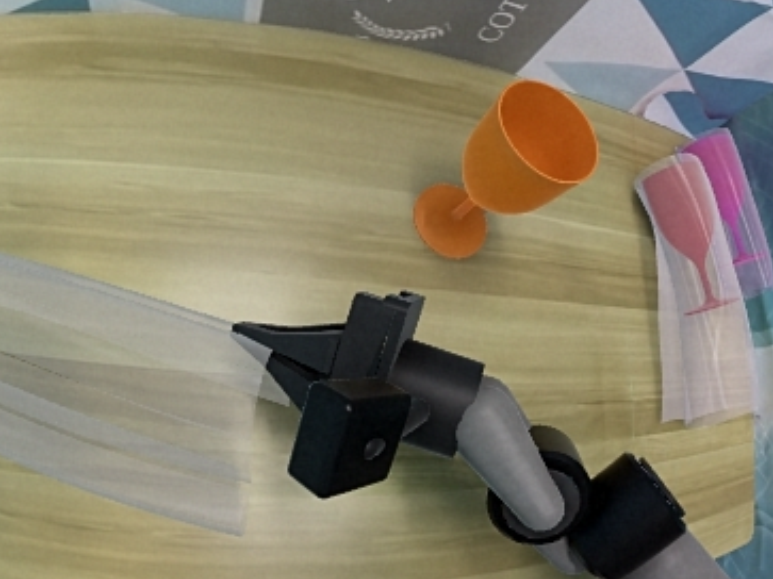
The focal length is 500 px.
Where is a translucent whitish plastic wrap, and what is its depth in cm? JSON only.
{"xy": [691, 292], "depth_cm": 48.0}
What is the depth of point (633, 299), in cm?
51.2
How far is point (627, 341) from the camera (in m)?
0.49
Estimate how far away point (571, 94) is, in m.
0.57
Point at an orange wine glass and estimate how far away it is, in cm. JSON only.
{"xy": [548, 130], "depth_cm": 35.6}
